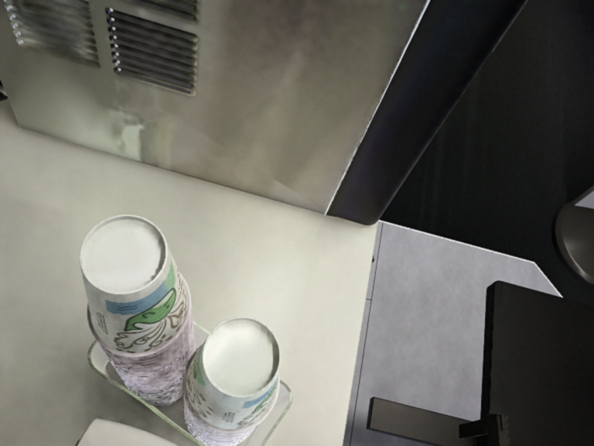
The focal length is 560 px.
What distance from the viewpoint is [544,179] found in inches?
81.33

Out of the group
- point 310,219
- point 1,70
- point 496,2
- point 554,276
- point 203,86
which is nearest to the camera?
point 496,2

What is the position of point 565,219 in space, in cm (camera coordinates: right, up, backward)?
(93.0, 1.2, -195.4)

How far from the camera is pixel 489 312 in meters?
0.83

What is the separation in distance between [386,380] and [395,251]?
16.35 inches

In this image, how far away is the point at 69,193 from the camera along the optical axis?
2.577 ft

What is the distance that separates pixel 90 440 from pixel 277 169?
1.641 ft

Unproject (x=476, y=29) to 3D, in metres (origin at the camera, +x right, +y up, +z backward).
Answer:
(0.161, 0.173, -0.506)

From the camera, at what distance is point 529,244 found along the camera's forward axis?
6.330 feet

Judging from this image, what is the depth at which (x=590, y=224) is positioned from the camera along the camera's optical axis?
194.5 centimetres

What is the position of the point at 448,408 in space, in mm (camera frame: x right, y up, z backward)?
(436, -534, -1629)

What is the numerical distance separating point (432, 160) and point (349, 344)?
136.9 cm

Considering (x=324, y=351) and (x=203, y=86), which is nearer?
(x=203, y=86)

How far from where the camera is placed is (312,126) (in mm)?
671

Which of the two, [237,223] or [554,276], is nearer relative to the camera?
[237,223]

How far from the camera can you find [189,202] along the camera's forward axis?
813 mm

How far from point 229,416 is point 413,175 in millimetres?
1610

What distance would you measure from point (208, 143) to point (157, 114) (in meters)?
0.07

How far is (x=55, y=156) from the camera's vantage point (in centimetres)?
80.7

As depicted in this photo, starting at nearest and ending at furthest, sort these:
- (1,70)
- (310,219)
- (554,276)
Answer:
(1,70) < (310,219) < (554,276)

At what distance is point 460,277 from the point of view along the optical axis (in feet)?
5.98

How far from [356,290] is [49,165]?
0.47 meters

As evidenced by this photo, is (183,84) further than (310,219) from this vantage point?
No
